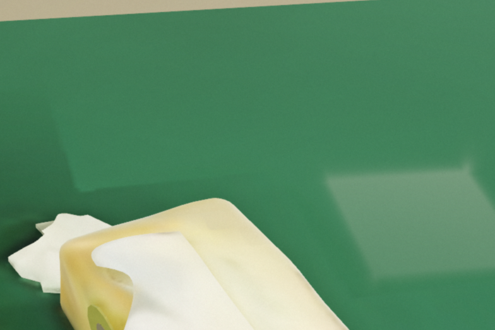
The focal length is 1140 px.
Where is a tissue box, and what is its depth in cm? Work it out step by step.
Pixel: (216, 304)
Opposite edges: (61, 308), (329, 308)
Size in pixels = 329 - 61 = 268 px
Physical size ≈ 13.7 cm
Distance from the camera = focal length * physical size / size in pixels = 1140 * 13.7 / 268 = 58.3 cm
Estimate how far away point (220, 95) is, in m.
0.802
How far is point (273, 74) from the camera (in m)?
0.830
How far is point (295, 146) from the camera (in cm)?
75.1
